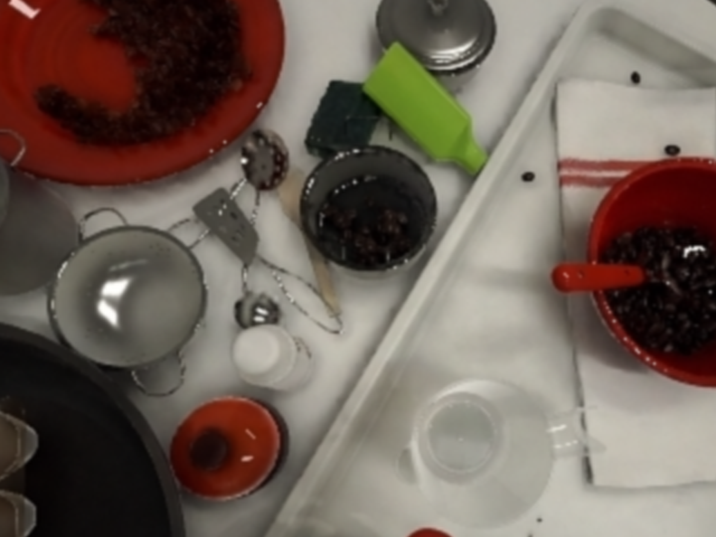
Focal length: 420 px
Q: The red handled spoon @ <562, 283> closer than 10 cm to the lens?
A. Yes
B. No
A: B
Q: Find the distance between the red plate @ <10, 48> and the orange lidded container @ <224, 457>.
A. 38.0 cm
B. 18.6 cm
C. 77.4 cm
D. 157.9 cm
A: A
Q: Q: distance between pixel <417, 287> and the red handled spoon @ <562, 283>?
A. 10.8 cm
B. 5.5 cm
C. 2.8 cm
D. 21.2 cm
A: A
Q: I'm checking: the red plate @ <10, 48> further than 20 cm from the camera?
A. No
B. Yes
A: B
Q: Is it the orange lidded container @ <224, 457> or pixel <417, 287> that's closer to the camera?
A. pixel <417, 287>
B. the orange lidded container @ <224, 457>
A: B
Q: Relative to the camera, is pixel <92, 227> nearer than pixel <517, 352>?
A. Yes
B. No
A: B
Q: distance from pixel <685, 189> to pixel <164, 368>?
A. 24.0 cm
B. 71.6 cm
C. 41.4 cm
D. 13.9 cm
A: C
